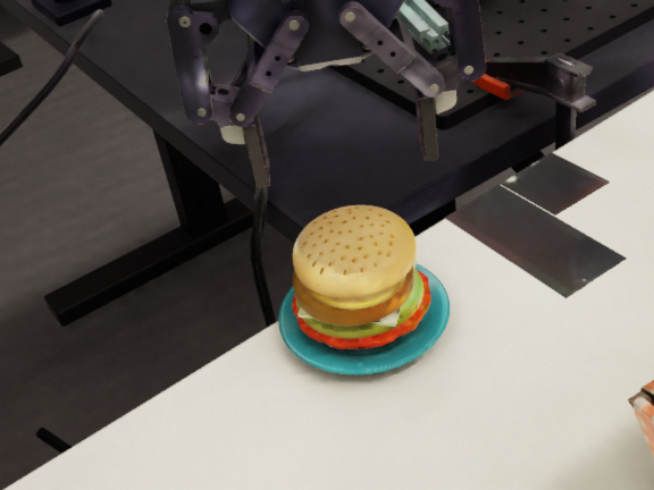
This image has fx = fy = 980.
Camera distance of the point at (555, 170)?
26.0 inches
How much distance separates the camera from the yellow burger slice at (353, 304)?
20.4 inches
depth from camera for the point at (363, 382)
21.1 inches
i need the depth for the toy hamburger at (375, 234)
20.8 inches
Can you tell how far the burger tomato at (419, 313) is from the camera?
21.4 inches
